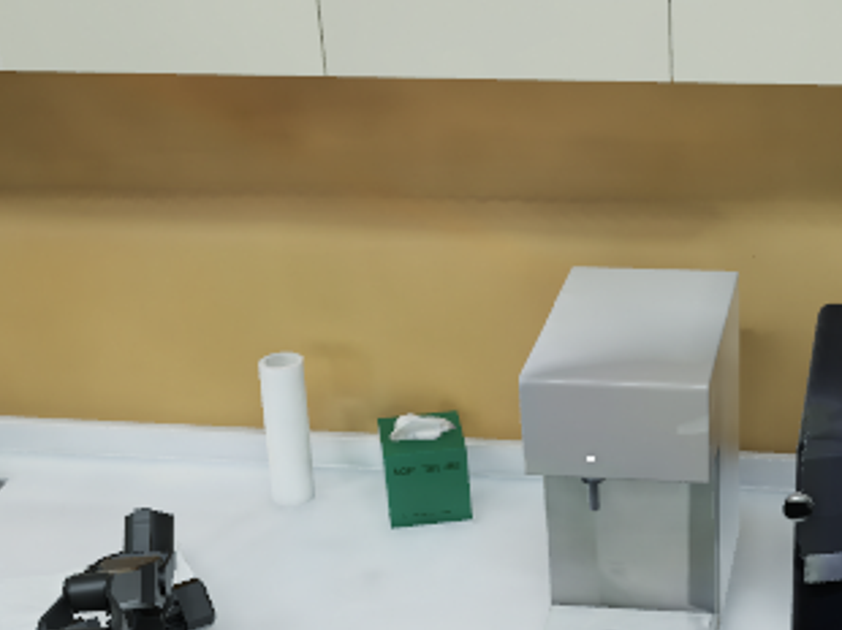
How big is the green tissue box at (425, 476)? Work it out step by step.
Physical size: about 15.2 cm
Edges: (419, 415), (431, 523)
Apparent size = sqrt((431 - 419)^2 + (523 - 415)^2) = 109 px
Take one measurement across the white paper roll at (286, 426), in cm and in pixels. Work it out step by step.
Physical size: about 21.8 cm
Edges: (279, 353), (294, 504)
Apparent size = sqrt((294 - 279)^2 + (504 - 353)^2) = 152 px
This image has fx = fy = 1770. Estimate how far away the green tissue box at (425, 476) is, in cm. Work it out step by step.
Depth = focal length * physical size / apparent size = 1770 * 15.2 / 109 = 246.8 cm
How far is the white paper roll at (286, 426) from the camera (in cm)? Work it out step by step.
Depth = focal length * physical size / apparent size = 1770 * 21.8 / 152 = 253.9 cm
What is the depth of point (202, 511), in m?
2.499
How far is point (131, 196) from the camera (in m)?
2.482
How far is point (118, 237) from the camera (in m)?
2.514
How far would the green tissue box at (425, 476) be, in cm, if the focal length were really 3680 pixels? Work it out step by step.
Depth = focal length * physical size / apparent size = 3680 * 15.2 / 109 = 513.2 cm
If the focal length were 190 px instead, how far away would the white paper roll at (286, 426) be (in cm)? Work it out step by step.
Depth = focal length * physical size / apparent size = 190 * 21.8 / 152 = 27.2 cm
